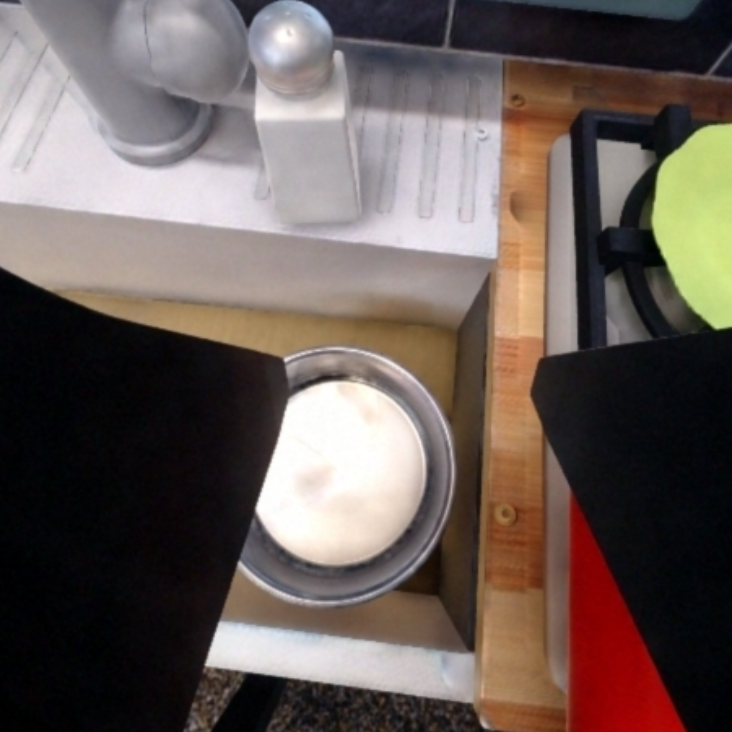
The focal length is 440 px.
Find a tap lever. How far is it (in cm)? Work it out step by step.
Position in the image: (184, 26)
Edges: (146, 8), (237, 8)
Span in pixels = 237 - 146 = 91 px
Real span ≈ 3.0 cm
Depth = focal length · real span / span in pixels = 440 · 3.0 / 91 = 14.5 cm
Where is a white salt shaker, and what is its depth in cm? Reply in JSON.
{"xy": [306, 91], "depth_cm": 13.2}
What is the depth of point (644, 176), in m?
0.17
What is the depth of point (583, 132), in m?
0.18
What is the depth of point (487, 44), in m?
0.22
